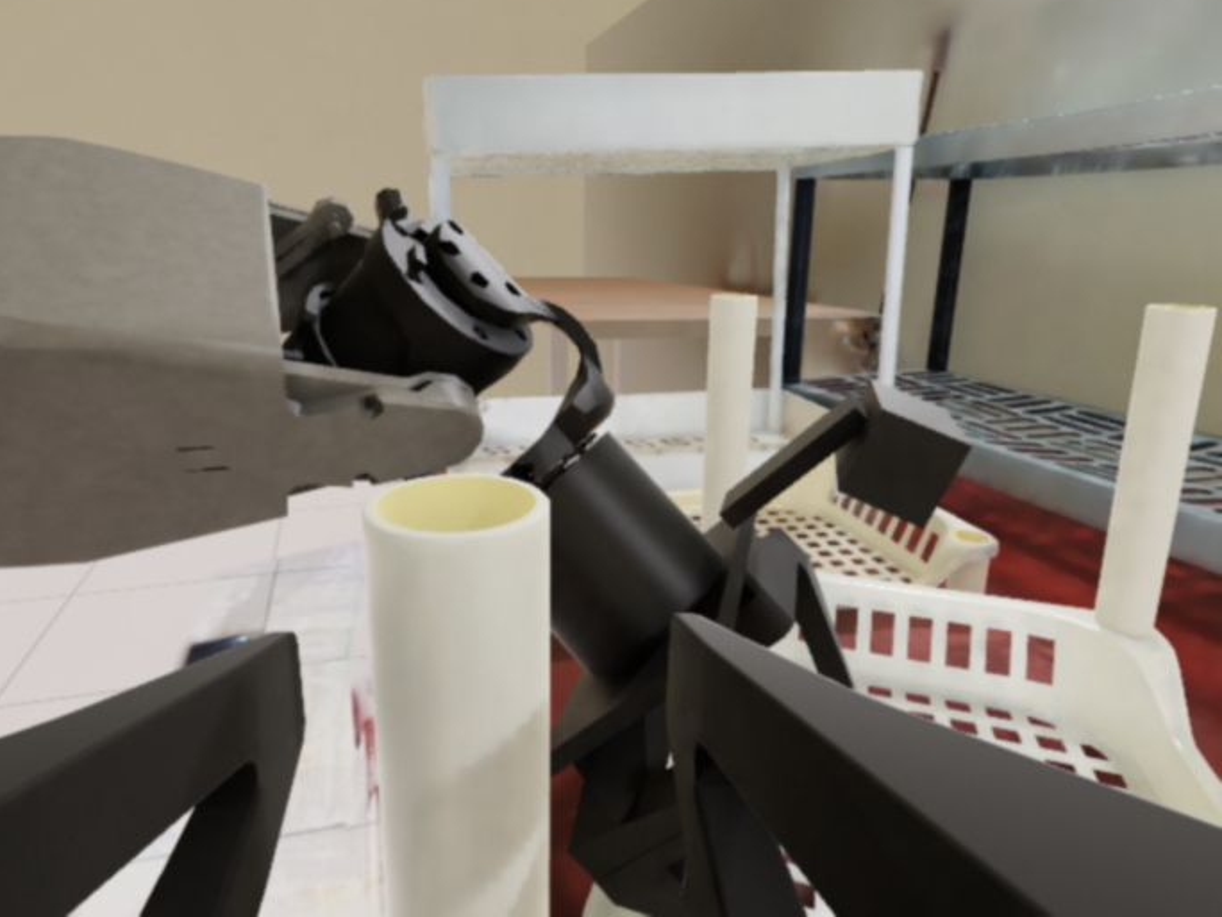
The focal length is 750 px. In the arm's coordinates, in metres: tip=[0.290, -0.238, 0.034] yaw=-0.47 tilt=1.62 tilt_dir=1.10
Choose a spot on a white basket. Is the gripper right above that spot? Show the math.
White basket: pixel (1142, 723)
Where the gripper would land: (484, 730)
Gap right in the picture ≈ 0.235 m
Gap up in the picture ≈ 0.171 m
Picture right, in the arm's axes = (cos(yaw), sin(yaw)) = (cos(-0.47), sin(-0.47)) = (0.892, -0.453)
Picture up, in the arm's axes = (-sin(yaw), cos(yaw)) = (0.453, 0.892)
Move = gap right * picture right + gap up * picture up = 0.235 * (0.892, -0.453) + 0.171 * (0.453, 0.892) = (0.287, 0.046) m
Goal = tip + move = (0.290, -0.238) + (0.287, 0.046) = (0.577, -0.192) m
Length of the move = sqrt(0.287^2 + 0.046^2) = 0.291 m
Lined up (within 0.02 m)? 0.291 >= 0.02, so no
